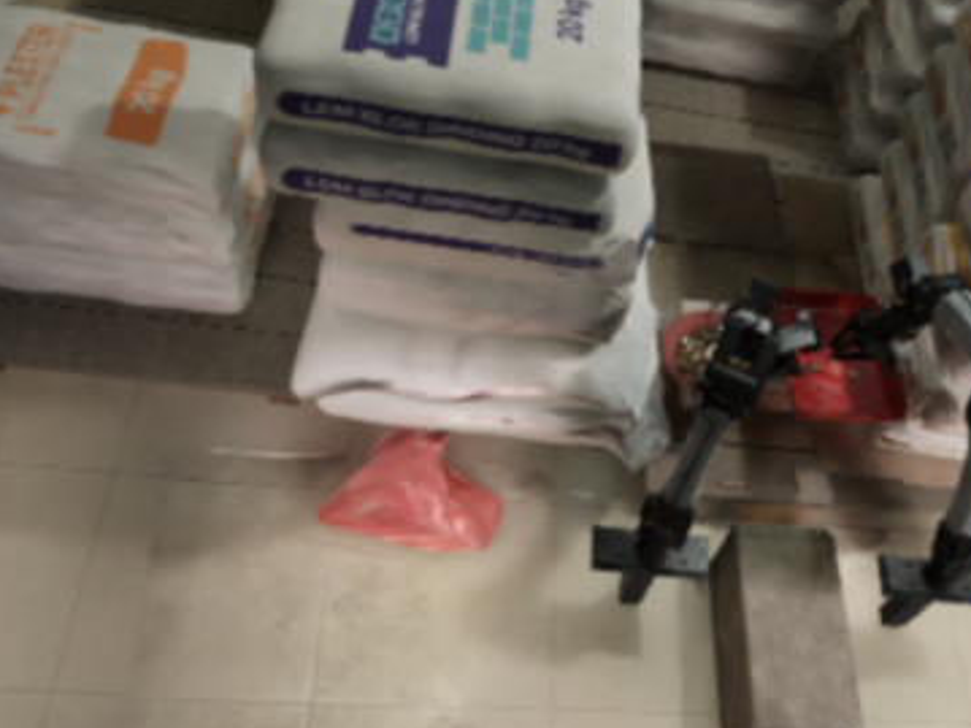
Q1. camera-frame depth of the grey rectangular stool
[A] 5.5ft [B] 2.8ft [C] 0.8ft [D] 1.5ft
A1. [A] 5.5ft

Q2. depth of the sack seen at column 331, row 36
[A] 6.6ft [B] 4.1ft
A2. [B] 4.1ft

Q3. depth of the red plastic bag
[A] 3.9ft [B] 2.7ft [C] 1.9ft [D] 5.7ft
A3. [D] 5.7ft

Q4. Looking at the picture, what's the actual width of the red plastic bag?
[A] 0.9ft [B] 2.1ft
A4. [A] 0.9ft

